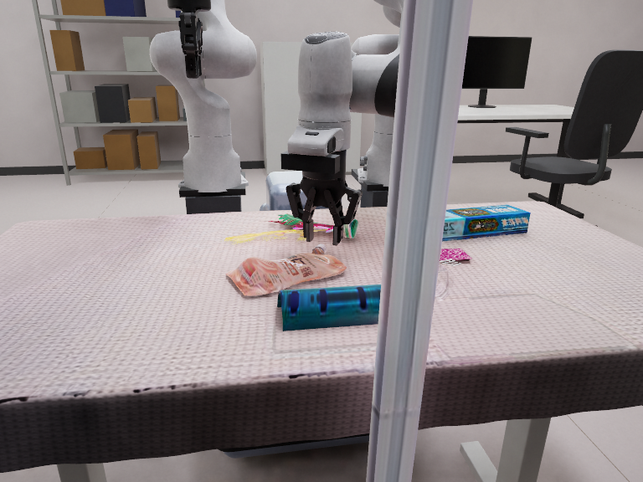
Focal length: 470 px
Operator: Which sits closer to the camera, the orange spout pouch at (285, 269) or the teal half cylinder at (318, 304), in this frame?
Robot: The teal half cylinder, I think.
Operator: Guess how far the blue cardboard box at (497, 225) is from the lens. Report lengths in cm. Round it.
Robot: Looks like 96 centimetres.
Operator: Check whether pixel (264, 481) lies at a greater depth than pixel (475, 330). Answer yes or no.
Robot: Yes
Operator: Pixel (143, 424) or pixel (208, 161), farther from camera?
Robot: pixel (208, 161)
